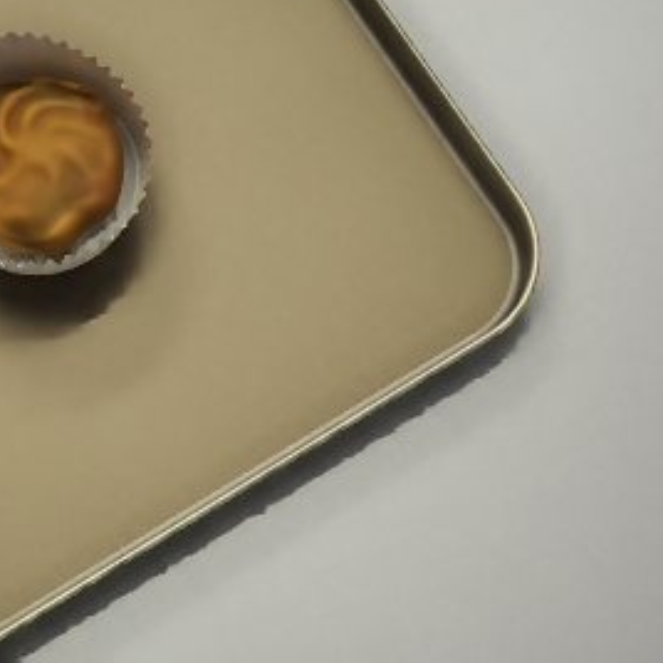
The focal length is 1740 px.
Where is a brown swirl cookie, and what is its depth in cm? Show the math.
Pixel: (58, 142)
Opposite edges: (39, 79), (39, 254)
Apparent size = 254 − 79 = 175 px
Physical size ≈ 4.4 cm
Distance = focal length × physical size ÷ apparent size = 1740 × 4.4 ÷ 175 = 43.7 cm
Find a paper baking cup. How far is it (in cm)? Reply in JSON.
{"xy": [53, 63], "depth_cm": 42.5}
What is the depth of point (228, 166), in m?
0.43
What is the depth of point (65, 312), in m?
0.42
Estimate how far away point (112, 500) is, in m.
0.41
